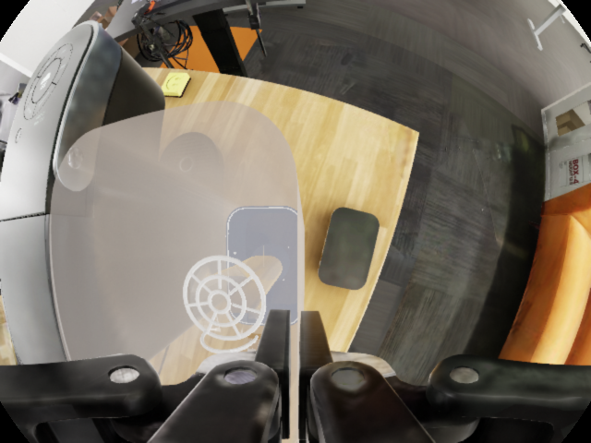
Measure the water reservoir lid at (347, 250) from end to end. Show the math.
Real size: about 11.8 cm
Opposite edges: (339, 286), (357, 210)
Size in the image = sqrt((357 - 339)^2 + (286 - 210)^2) = 78 px
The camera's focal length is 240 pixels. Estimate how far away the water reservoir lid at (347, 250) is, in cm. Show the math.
Distance = focal length * real size / size in the image = 240 * 11.8 / 78 = 36.3 cm
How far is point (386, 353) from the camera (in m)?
1.070
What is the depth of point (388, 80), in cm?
114.1
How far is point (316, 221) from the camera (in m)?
0.381
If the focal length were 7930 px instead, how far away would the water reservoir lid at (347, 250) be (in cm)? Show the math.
Distance = focal length * real size / size in the image = 7930 * 11.8 / 78 = 1199.7 cm
